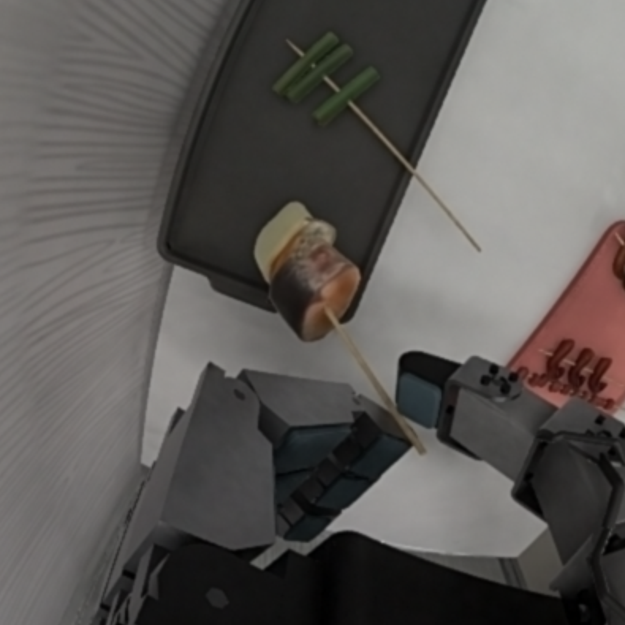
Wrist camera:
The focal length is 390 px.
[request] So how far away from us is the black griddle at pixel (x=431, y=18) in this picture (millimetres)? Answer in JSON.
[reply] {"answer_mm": 240}
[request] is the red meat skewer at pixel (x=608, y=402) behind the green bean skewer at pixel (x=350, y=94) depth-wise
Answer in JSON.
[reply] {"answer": true}
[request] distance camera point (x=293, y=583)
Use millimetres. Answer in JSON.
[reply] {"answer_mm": 62}
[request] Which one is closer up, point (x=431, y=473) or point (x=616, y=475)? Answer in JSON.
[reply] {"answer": "point (x=616, y=475)"}
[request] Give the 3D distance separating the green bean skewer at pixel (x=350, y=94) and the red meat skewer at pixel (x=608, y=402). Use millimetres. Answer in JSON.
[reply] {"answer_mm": 496}
